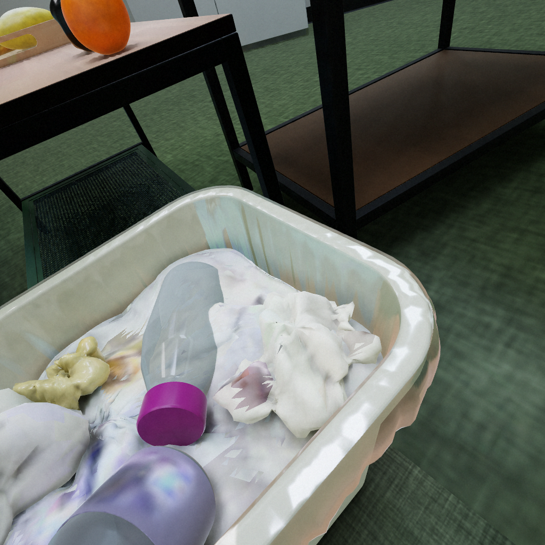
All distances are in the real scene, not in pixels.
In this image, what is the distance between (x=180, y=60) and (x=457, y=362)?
537 mm

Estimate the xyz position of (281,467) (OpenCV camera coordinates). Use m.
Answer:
(0.005, 0.103, 0.169)

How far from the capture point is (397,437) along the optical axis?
435 millimetres

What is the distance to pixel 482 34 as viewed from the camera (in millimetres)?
1457

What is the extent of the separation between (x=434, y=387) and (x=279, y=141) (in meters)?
0.648

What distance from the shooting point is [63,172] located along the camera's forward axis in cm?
148.7

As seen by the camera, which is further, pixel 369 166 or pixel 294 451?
pixel 369 166

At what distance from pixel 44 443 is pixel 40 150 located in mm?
2221

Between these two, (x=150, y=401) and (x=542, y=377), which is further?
(x=542, y=377)

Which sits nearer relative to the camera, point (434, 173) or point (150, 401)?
point (150, 401)

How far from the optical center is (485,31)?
147.2 centimetres

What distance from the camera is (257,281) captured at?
263 mm

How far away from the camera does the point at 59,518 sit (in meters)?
0.142

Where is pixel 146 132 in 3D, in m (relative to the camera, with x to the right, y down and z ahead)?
(-0.640, -0.707, 1.605)

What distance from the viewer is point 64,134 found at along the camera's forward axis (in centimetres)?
194.4

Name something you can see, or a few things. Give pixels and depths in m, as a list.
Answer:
- tray (52,29): 0.549 m
- crumpled tissue (302,366): 0.153 m
- translucent bottle (167,404): 0.157 m

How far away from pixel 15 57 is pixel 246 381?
70.8cm

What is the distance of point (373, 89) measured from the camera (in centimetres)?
90.5
